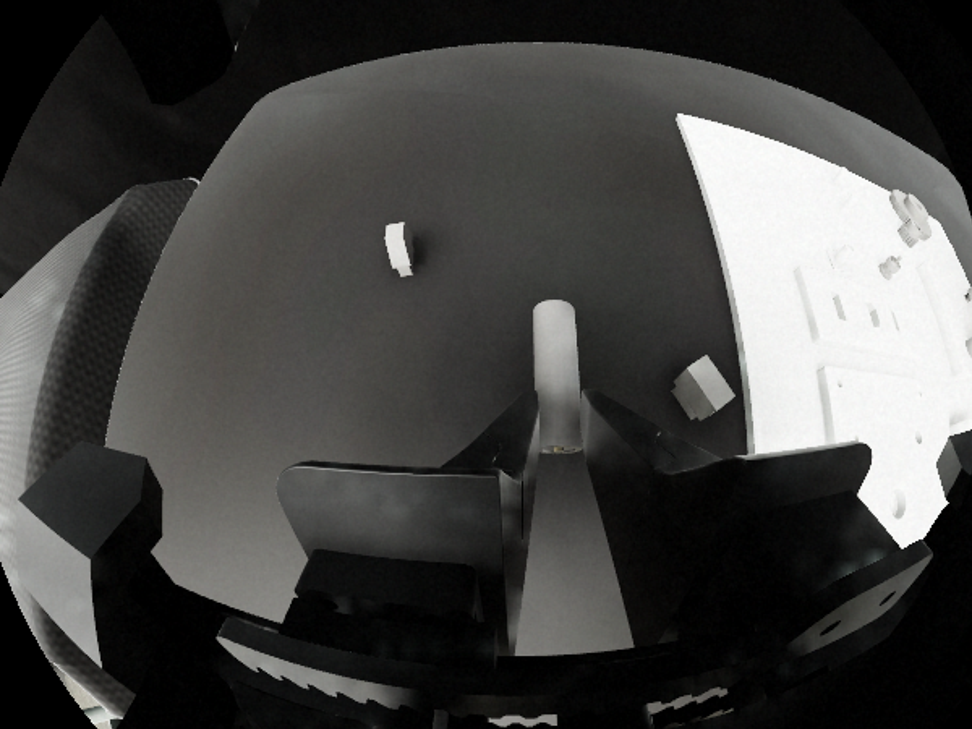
wrist image vertical delta from the gripper's centerline to the small white block @ 404,248 ... 4.1 centimeters up.
the small white block @ 404,248 L/R of the jaws ... Left.
L/R of the gray block @ 715,392 w.r.t. gripper ... Right.
